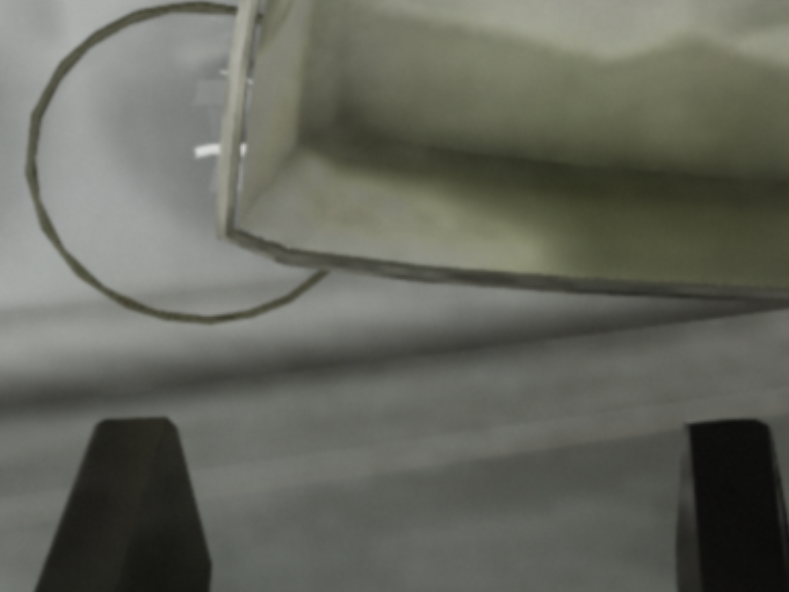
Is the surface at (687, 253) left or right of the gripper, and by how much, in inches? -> right by 1.1 in
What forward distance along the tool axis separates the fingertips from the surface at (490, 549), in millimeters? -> 28 mm
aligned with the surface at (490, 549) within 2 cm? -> no
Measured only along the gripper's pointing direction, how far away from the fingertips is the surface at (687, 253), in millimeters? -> 59 mm
